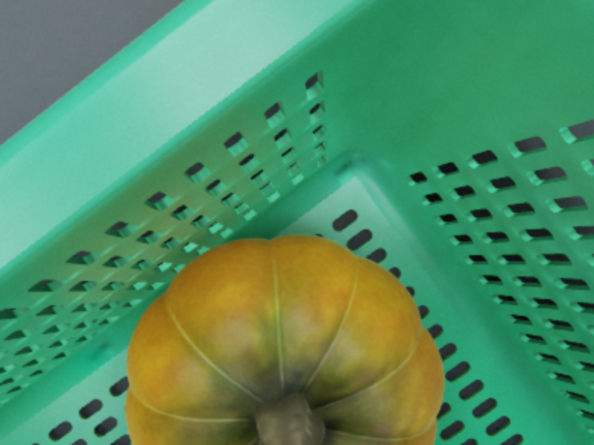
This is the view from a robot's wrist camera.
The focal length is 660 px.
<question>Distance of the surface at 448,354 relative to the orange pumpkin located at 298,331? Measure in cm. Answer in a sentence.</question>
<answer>The segment joining the orange pumpkin located at 298,331 and the surface at 448,354 has a length of 7.8 centimeters.</answer>
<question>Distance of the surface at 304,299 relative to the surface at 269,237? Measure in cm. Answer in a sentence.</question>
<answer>The segment joining the surface at 269,237 and the surface at 304,299 has a length of 5.1 centimeters.</answer>
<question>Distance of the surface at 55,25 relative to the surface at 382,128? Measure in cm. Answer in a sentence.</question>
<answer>The segment joining the surface at 382,128 and the surface at 55,25 has a length of 9.7 centimeters.</answer>
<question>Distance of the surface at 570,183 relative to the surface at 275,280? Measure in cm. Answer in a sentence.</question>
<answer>The segment joining the surface at 275,280 and the surface at 570,183 has a length of 6.3 centimeters.</answer>
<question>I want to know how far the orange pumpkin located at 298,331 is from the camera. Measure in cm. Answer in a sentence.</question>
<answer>The distance between the lens and the orange pumpkin located at 298,331 is 14.4 centimeters.</answer>
